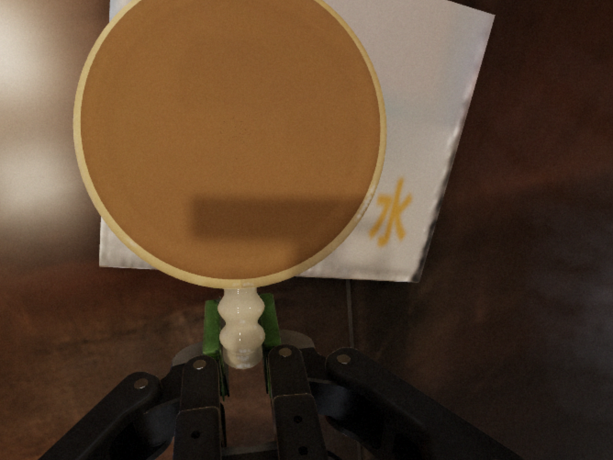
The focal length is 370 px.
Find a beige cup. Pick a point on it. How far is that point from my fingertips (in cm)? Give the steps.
Where the fingertips would meet: pixel (240, 316), depth ≈ 17.0 cm
Beige cup: pixel (207, 107), depth ≈ 10.2 cm
Ahead = object depth - fingertip depth = 10.2 - 17.0 = -6.8 cm
Right of the fingertips ≈ -0.6 cm
Down from the fingertips ≈ -6.9 cm
Straight-line distance = √(ahead² + right² + down²) = √((-6.8)² + (-0.6)² + (-6.9)²) = 9.7 cm
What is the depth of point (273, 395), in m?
0.111
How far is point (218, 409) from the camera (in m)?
0.107
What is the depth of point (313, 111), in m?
0.104
